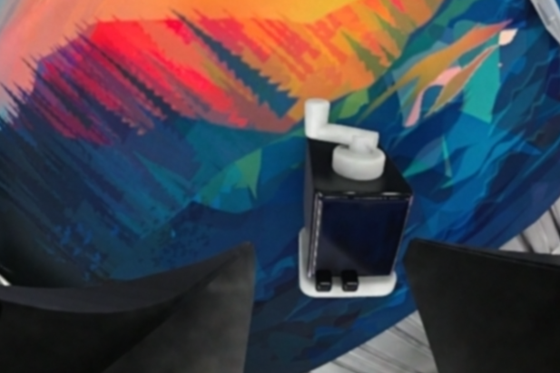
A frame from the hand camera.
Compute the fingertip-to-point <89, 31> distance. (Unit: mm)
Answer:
202 mm, roughly.
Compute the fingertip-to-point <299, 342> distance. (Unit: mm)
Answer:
241 mm, roughly.
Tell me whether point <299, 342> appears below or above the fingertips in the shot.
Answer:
In the shot, point <299, 342> is below the fingertips.
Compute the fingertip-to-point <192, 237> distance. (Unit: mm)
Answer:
163 mm, roughly.
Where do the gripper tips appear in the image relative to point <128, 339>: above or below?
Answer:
The gripper tips appear above point <128, 339> in the image.
